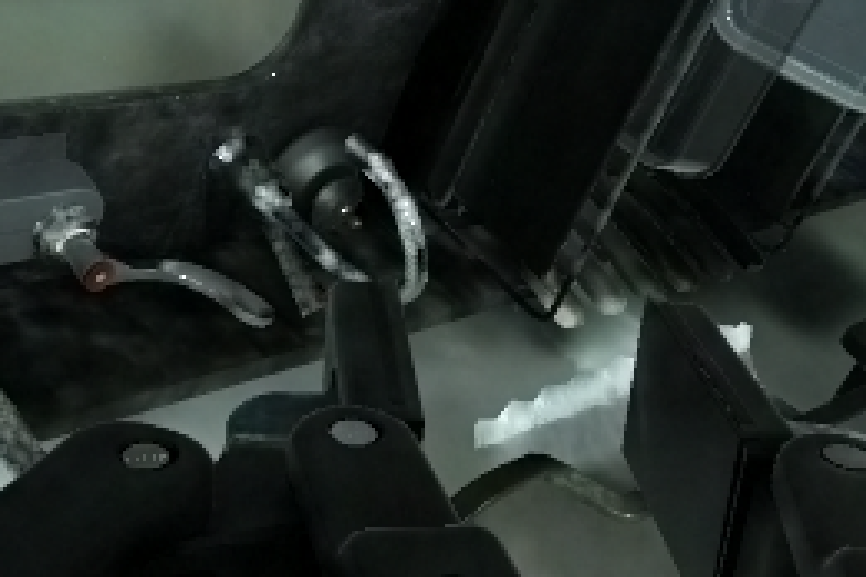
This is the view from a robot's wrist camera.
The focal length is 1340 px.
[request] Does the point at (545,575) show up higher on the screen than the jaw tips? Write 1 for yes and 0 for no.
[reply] 0
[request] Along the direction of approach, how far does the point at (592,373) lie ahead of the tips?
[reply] 38.4 centimeters
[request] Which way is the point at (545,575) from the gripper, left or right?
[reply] Right
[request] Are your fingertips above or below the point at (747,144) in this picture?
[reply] Below
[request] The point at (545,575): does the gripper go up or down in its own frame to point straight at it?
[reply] Down
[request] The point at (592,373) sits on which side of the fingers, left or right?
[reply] Right
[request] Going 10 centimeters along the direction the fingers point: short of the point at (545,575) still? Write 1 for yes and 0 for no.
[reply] 1
